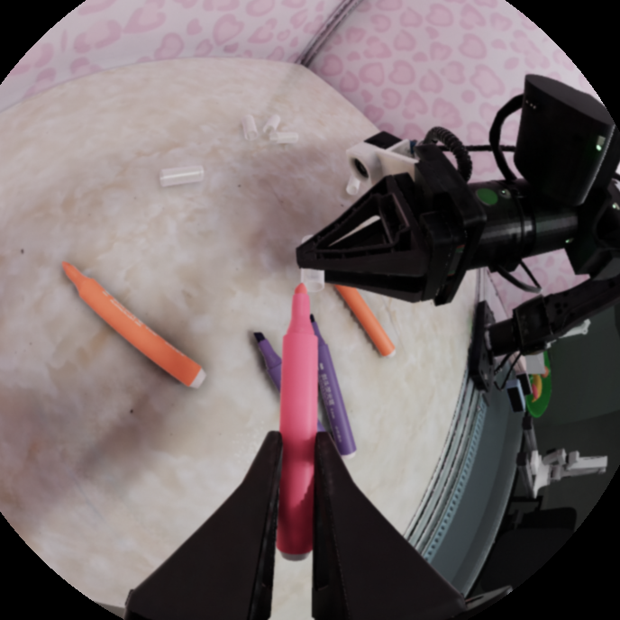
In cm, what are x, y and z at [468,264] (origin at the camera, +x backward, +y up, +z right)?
(-12.2, 2.5, 9.1)

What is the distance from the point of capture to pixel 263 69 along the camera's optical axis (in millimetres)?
322

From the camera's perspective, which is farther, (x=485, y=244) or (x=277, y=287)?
(x=277, y=287)

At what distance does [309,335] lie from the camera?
0.101 metres

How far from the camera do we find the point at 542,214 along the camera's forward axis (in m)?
0.102

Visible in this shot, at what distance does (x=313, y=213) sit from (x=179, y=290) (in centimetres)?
16.2

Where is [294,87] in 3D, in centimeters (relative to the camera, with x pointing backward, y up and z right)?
(-34.7, 42.4, -2.3)

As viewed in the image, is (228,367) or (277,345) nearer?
(228,367)

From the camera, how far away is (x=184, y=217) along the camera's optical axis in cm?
17.2

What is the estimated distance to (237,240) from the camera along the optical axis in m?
0.194

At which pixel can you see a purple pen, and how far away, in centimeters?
(268, 354), 16.9 centimeters

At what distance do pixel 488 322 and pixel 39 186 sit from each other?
69.1 centimetres

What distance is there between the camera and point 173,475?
11.9 cm

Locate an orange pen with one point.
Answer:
[354, 304]

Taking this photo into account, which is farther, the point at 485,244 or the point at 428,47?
the point at 428,47

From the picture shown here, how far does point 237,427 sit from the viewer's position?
0.503 feet

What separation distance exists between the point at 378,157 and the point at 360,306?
133 millimetres

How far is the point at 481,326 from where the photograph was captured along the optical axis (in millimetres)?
407

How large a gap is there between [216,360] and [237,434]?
2.12 inches
